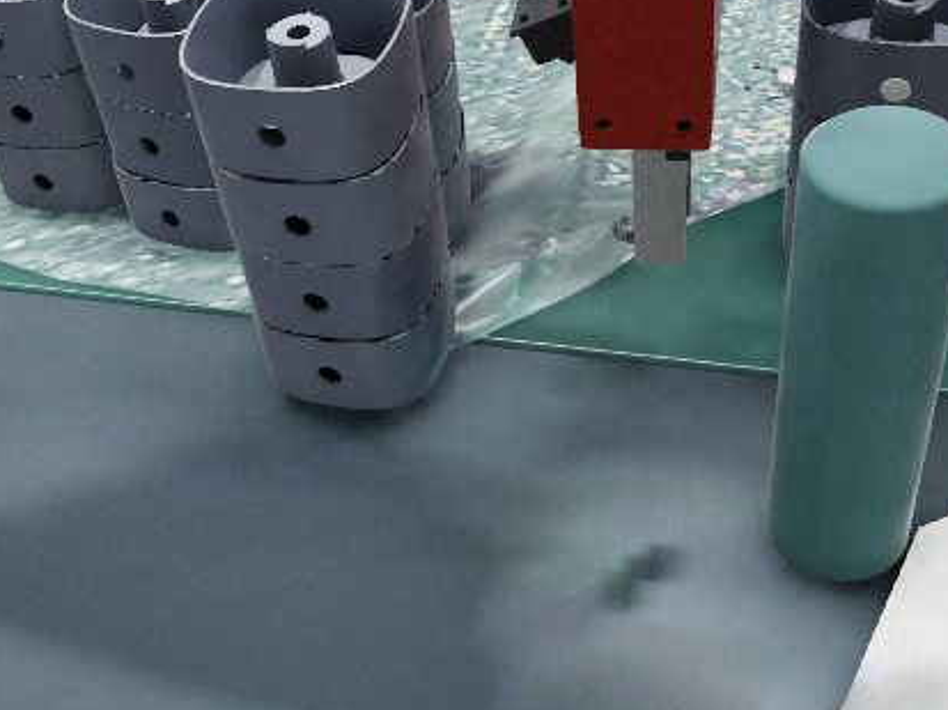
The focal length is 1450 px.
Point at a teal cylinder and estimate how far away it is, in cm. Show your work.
Location: (896, 313)
Edges: (782, 335), (945, 350)
Size in the image = sqrt((945 - 782)**2 + (350 - 335)**2) = 164 px
True size ~ 5.1 cm
Depth = focal length * true size / size in the image = 1450 * 5.1 / 164 = 45.1 cm
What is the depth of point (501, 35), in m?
0.815
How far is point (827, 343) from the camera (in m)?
0.462
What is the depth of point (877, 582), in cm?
54.2
